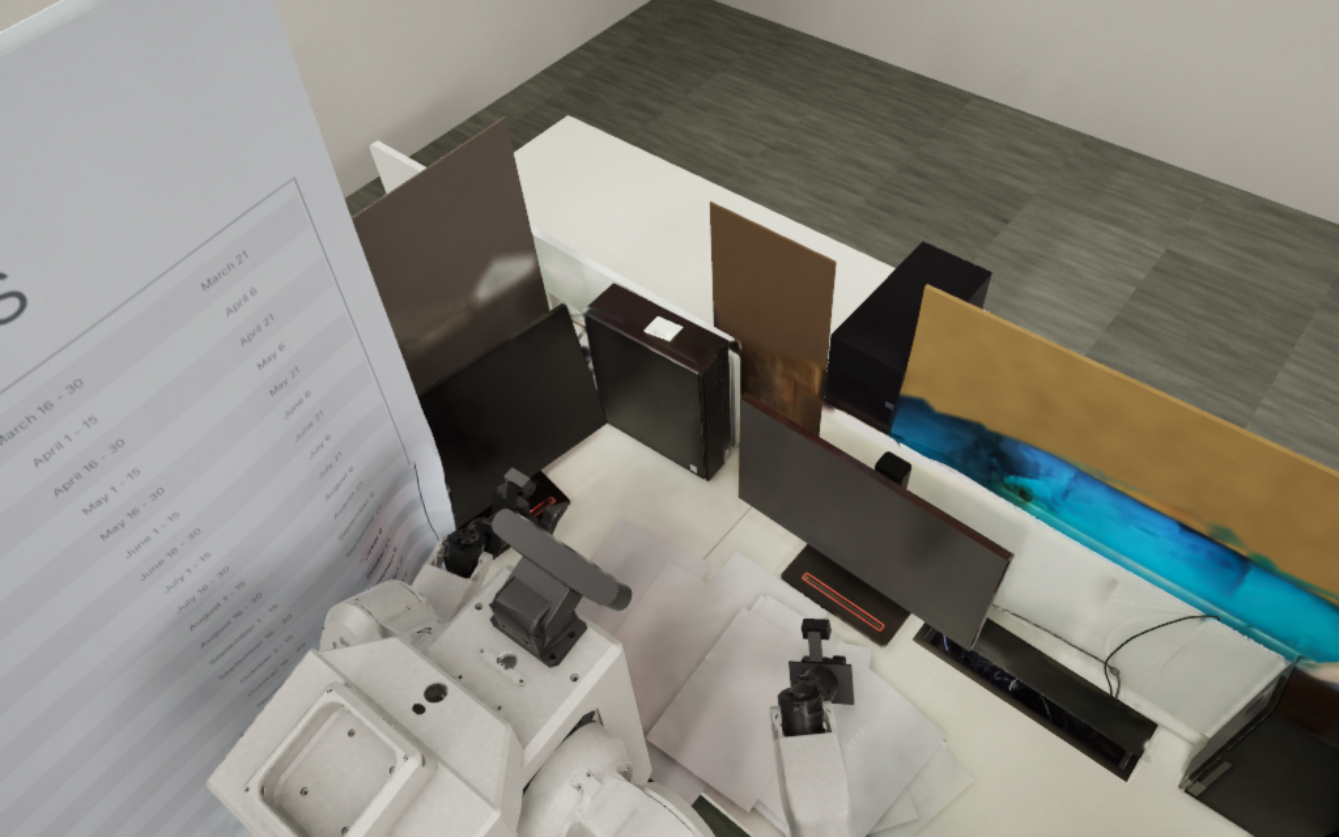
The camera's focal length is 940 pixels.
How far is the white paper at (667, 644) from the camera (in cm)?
178.2
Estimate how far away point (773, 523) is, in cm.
186.3
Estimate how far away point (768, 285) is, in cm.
159.1
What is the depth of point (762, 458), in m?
1.62
